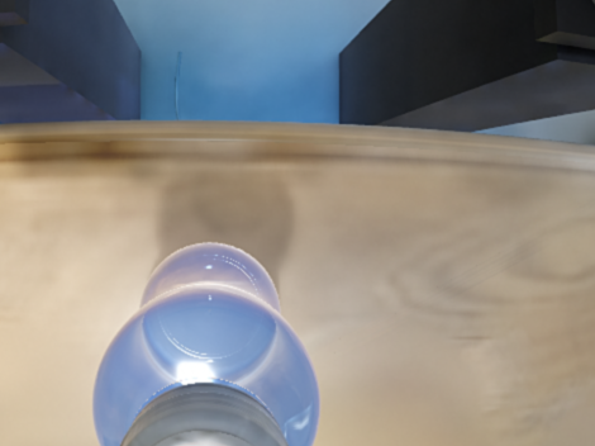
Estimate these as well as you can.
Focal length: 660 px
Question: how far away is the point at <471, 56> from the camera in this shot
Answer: 50.8 centimetres

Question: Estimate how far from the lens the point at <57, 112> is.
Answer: 66.6 centimetres

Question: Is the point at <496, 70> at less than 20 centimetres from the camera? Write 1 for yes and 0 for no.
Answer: 0

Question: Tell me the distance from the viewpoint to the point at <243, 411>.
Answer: 13.4 centimetres

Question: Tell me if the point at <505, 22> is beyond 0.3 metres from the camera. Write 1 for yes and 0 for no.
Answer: 1

